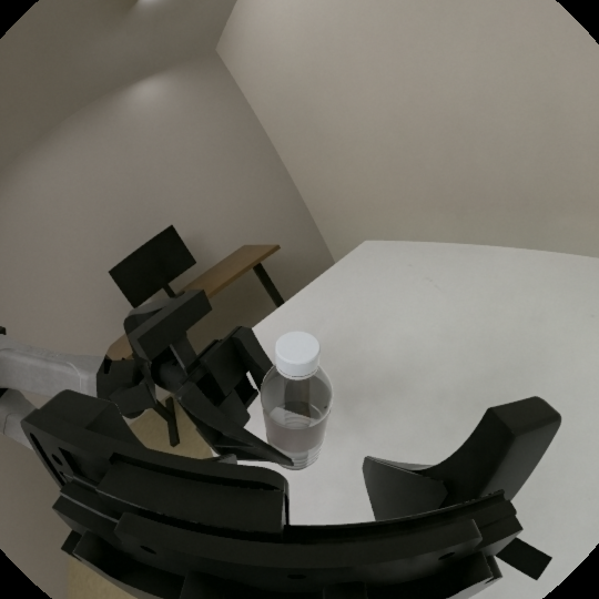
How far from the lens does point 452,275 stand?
1.803 feet

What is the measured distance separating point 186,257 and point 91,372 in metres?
1.78

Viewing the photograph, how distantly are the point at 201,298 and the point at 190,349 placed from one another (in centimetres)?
5.8

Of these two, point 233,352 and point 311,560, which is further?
point 233,352

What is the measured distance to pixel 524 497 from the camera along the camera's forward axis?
161 millimetres

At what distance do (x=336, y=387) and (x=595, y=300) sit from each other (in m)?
0.51

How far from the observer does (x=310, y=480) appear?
12.86 inches

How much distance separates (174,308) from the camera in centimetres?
24.1

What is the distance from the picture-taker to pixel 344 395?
439 mm

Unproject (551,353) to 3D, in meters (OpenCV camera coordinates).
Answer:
(0.372, 0.082, 0.269)

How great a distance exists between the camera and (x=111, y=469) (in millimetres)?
30

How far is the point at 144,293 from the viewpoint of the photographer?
176.4cm

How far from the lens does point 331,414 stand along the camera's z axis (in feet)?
1.37

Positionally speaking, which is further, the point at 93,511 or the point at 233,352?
the point at 233,352

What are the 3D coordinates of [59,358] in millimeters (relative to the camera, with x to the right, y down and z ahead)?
(-294, 75, 233)

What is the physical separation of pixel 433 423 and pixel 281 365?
0.898 ft

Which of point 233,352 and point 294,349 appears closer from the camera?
point 294,349

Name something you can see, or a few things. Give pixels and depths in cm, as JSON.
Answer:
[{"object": "clear bottle", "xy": [301, 398], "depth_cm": 17.4}]
